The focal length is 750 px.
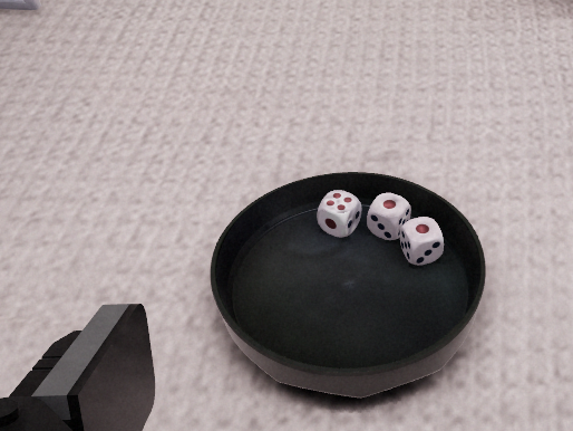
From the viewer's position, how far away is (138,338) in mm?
141

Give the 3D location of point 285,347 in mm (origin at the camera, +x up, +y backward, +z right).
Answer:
(-38, -217, 0)

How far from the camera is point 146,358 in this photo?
0.477ft

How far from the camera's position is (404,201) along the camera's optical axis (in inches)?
9.51

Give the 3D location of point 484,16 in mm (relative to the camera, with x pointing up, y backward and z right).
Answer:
(94, -357, 94)

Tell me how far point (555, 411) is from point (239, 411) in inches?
3.53

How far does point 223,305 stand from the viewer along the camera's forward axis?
0.215 meters

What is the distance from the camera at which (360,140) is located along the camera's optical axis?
29.6 centimetres

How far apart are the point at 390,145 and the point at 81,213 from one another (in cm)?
11.6

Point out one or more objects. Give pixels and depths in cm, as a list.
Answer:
- white die [340, 211]: 24.0 cm

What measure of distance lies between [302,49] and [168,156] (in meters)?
0.088

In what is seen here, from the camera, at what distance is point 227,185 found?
0.924 ft

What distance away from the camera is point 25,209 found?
28.0cm

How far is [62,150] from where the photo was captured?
30.3 centimetres
